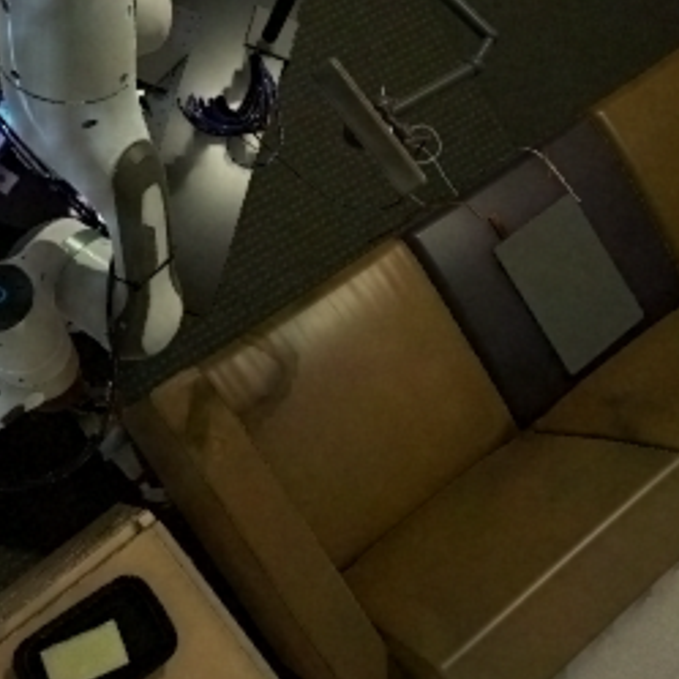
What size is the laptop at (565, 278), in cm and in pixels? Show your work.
True span: about 33.7 cm
Edges: (530, 221), (607, 348)
Span in pixels = sqrt((607 - 530)^2 + (348 - 221)^2) = 149 px
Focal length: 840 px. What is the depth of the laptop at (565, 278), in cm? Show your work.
Depth = focal length * true span / span in pixels = 840 * 33.7 / 149 = 190.0 cm
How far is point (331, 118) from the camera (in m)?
2.301
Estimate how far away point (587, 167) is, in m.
1.933
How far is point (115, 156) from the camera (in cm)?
71.1
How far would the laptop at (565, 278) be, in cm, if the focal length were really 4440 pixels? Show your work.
Depth = focal length * true span / span in pixels = 4440 * 33.7 / 149 = 1004.2 cm
